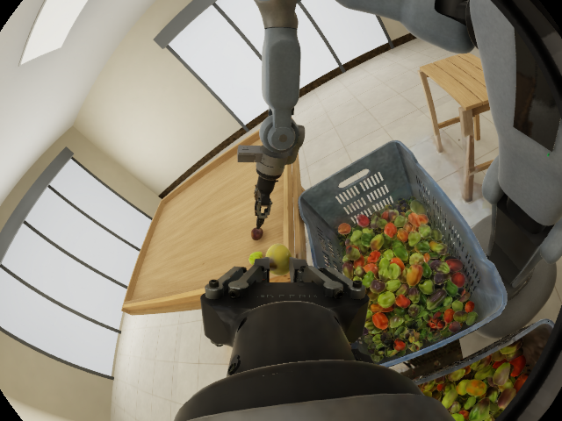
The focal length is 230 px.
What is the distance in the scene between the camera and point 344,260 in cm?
74.3

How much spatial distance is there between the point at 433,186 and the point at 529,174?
31.3 centimetres

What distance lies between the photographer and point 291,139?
498mm

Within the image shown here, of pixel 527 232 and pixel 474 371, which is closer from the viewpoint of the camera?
pixel 527 232

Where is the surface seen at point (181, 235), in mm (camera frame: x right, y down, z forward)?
(-542, 136, 1166)

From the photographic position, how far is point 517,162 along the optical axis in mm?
218

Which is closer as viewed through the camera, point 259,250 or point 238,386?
point 238,386

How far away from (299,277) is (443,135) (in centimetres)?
199.6

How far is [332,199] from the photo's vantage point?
2.601ft

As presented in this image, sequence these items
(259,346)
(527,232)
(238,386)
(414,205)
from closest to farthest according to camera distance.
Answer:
(238,386)
(259,346)
(527,232)
(414,205)

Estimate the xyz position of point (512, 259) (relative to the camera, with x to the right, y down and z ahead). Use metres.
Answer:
(0.712, 0.150, 0.438)

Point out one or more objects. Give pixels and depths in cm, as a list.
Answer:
- yellow pepper [282,255]: 21.5 cm
- blue crate [491,288]: 31.1 cm

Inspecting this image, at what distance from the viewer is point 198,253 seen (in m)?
0.949

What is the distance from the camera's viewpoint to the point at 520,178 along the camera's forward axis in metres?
0.229

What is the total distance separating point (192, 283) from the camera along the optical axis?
854 millimetres

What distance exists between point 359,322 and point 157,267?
1.297 meters

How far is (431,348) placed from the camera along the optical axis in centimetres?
29.9

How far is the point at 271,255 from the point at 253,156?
373mm
